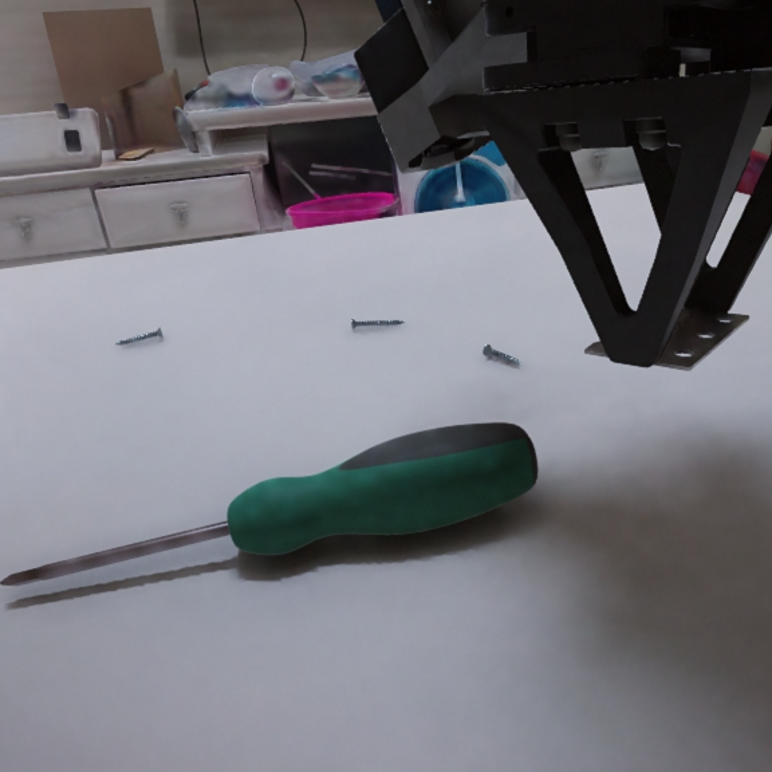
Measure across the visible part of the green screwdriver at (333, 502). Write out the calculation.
Real size ≈ 18.1 cm
Edge pixels: (4, 585), (536, 452)
Size in the image = √((536 − 4)² + (585 − 452)²) = 548 px
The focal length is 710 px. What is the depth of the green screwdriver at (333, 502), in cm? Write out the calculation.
Distance = focal length × real size ÷ size in the image = 710 × 18.1 ÷ 548 = 23.5 cm
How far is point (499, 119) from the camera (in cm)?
18.0
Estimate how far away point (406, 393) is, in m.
0.358
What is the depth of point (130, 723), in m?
0.190
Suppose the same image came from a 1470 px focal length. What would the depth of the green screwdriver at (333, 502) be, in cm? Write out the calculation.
Distance = focal length × real size ÷ size in the image = 1470 × 18.1 ÷ 548 = 48.6 cm
